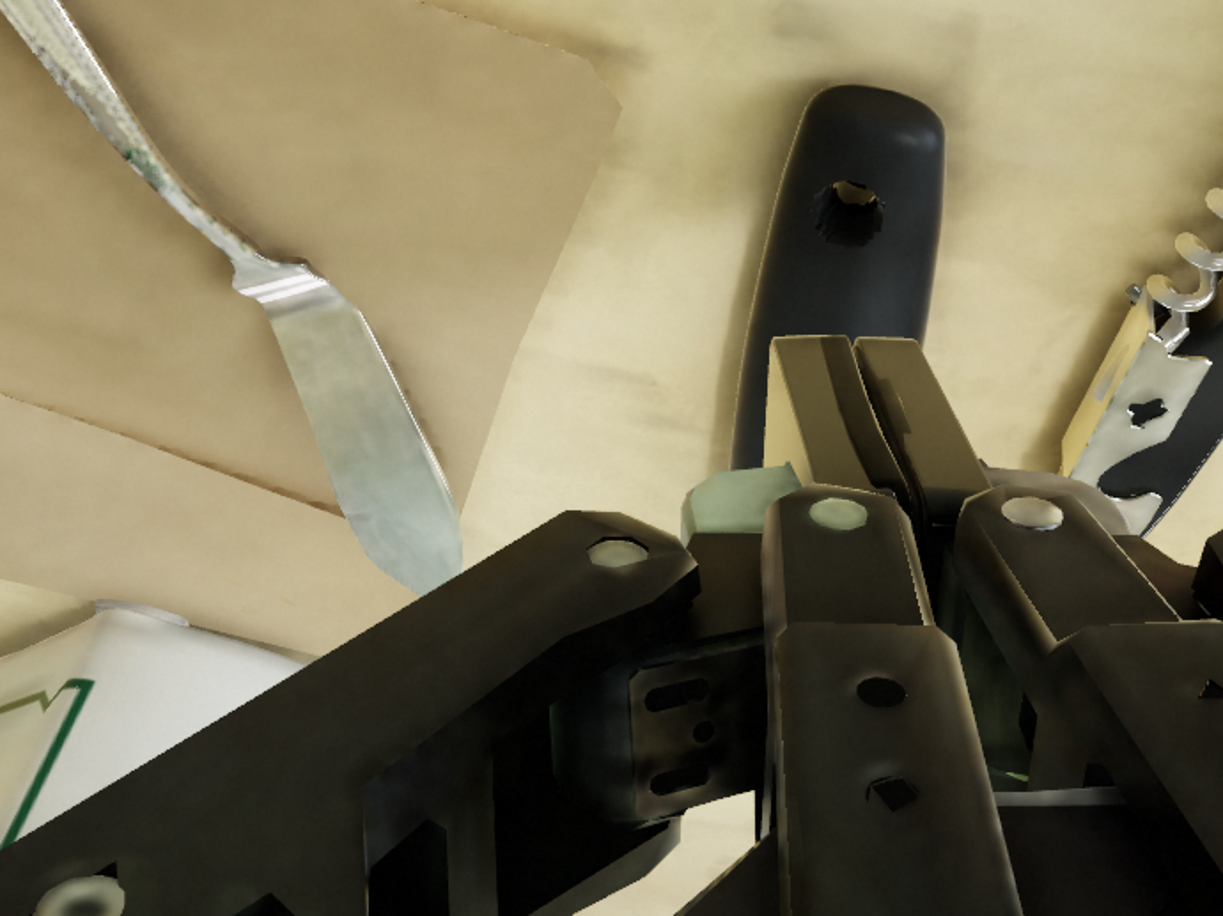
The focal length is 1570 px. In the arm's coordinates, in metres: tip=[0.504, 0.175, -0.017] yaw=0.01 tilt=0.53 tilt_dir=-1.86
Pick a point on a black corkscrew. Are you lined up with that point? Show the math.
Black corkscrew: at (1129, 406)
Going straight down, the gripper lands at: (869, 44)
Offset right in the picture ≈ 0.050 m
Offset up in the picture ≈ -0.058 m
Picture right, in the arm's axes = (cos(yaw), sin(yaw)) = (cos(0.01), sin(0.01)) = (1.000, 0.010)
Picture up, in the arm's axes = (-sin(yaw), cos(yaw)) = (-0.010, 1.000)
Move = offset right × picture right + offset up × picture up = 0.050 × (1.000, 0.010) + (-0.058) × (-0.010, 1.000) = (0.051, -0.058) m
New position = tip + move = (0.504, 0.175) + (0.051, -0.058) = (0.555, 0.117) m
Length of the move = √(0.051² + (-0.058)²) = 0.077 m
Lined up (within 0.02 m)? 0.077 ≥ 0.02, so no
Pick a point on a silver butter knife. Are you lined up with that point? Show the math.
Silver butter knife: at (403, 470)
Going straight down, the gripper lands at: (869, 44)
Offset right in the picture ≈ -0.068 m
Offset up in the picture ≈ -0.095 m
Picture right, in the arm's axes = (cos(yaw), sin(yaw)) = (cos(0.01), sin(0.01)) = (1.000, 0.010)
Picture up, in the arm's axes = (-sin(yaw), cos(yaw)) = (-0.010, 1.000)
Move = offset right × picture right + offset up × picture up = -0.068 × (1.000, 0.010) + (-0.095) × (-0.010, 1.000) = (-0.067, -0.096) m
New position = tip + move = (0.504, 0.175) + (-0.067, -0.096) = (0.437, 0.079) m
Length of the move = √((-0.067)² + (-0.096)²) = 0.117 m
Lined up (within 0.02 m)? 0.117 ≥ 0.02, so no
